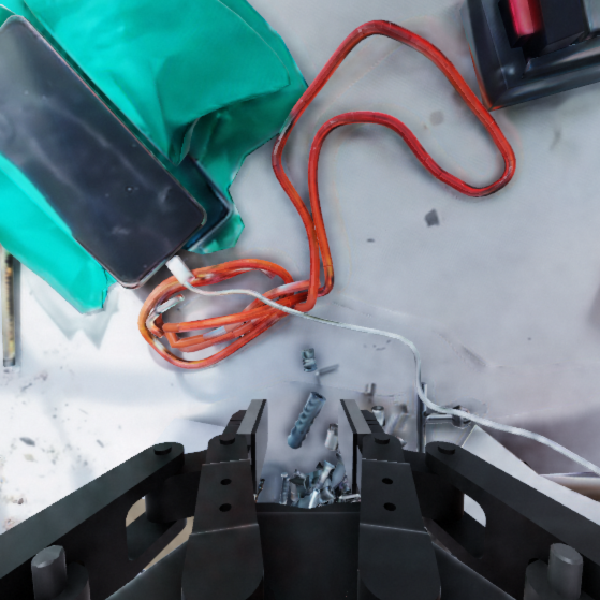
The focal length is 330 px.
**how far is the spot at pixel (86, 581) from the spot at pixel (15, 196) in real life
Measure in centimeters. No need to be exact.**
Roughly 25 cm.

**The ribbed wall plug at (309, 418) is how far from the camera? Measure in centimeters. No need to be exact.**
It's about 23 cm away.

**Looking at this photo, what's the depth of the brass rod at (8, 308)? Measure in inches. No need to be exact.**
Close to 9 in.

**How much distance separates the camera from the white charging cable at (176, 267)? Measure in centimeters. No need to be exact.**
Approximately 22 cm.

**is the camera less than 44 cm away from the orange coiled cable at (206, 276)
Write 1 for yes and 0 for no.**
1

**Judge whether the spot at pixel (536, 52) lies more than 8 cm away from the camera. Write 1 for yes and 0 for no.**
1

